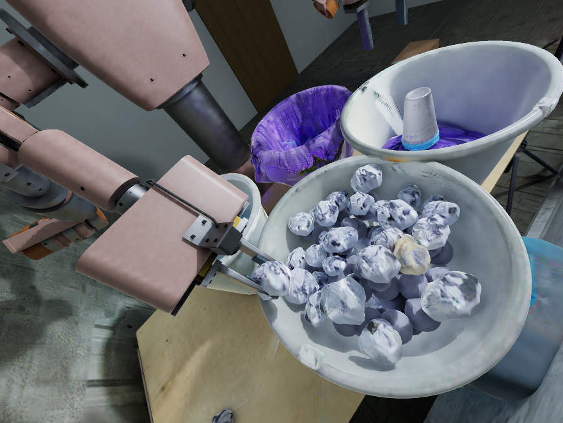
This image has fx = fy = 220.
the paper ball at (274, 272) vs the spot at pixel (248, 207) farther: The spot at pixel (248, 207)
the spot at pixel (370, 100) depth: 0.472m
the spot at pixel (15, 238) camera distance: 0.402m
